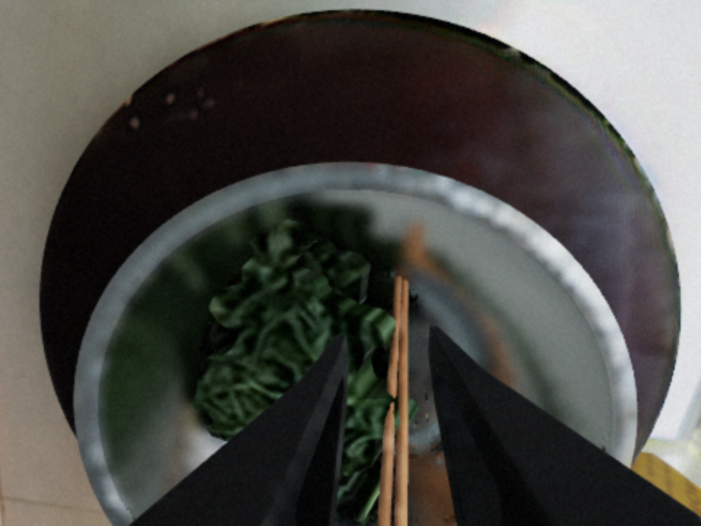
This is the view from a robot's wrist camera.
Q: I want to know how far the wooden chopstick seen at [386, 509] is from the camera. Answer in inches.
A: It's about 5.4 in away.
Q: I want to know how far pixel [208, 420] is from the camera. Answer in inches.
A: It's about 6.7 in away.
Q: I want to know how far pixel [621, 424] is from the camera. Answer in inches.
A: It's about 4.0 in away.
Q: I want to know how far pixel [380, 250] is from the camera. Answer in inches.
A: It's about 6.0 in away.
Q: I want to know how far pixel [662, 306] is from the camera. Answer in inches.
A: It's about 5.8 in away.
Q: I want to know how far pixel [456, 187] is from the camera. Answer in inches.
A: It's about 3.6 in away.
